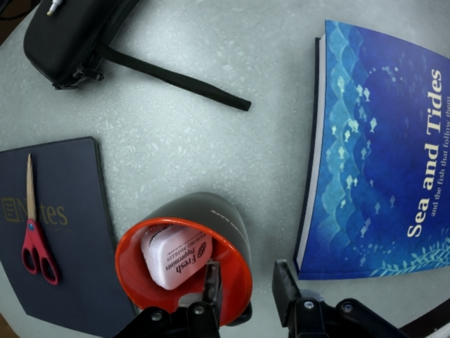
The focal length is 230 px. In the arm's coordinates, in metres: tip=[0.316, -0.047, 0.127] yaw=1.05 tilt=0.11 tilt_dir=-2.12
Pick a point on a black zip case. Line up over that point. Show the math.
Black zip case: pixel (79, 47)
Where the gripper would land: (247, 243)
Error right in the picture: about -0.138 m
Error up in the picture: about 0.162 m
Picture right, in the arm's axes = (cos(yaw), sin(yaw)) = (cos(1.05), sin(1.05)) = (0.498, 0.867)
Picture up, in the arm's axes = (-sin(yaw), cos(yaw)) = (-0.867, 0.498)
Move = error right * picture right + error up * picture up = -0.138 * (0.498, 0.867) + 0.162 * (-0.867, 0.498) = (-0.209, -0.039) m
Target = tip + move = (0.316, -0.047) + (-0.209, -0.039) = (0.107, -0.086) m
Distance to move = sqrt((-0.209)^2 + (-0.039)^2) = 0.213 m
Lined up before the move (within 0.02 m)? 0.213 >= 0.02, so no
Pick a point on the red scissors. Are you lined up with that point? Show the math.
Red scissors: pixel (43, 249)
Where the gripper would land: (247, 243)
Error right in the picture: about -0.248 m
Error up in the picture: about -0.049 m
Picture right, in the arm's axes = (cos(yaw), sin(yaw)) = (cos(1.05), sin(1.05)) = (0.498, 0.867)
Picture up, in the arm's axes = (-sin(yaw), cos(yaw)) = (-0.867, 0.498)
Move = error right * picture right + error up * picture up = -0.248 * (0.498, 0.867) + (-0.049) * (-0.867, 0.498) = (-0.081, -0.239) m
Target = tip + move = (0.316, -0.047) + (-0.081, -0.239) = (0.235, -0.286) m
Distance to move = sqrt((-0.081)^2 + (-0.239)^2) = 0.252 m
Lined up (within 0.02 m)? 0.252 >= 0.02, so no
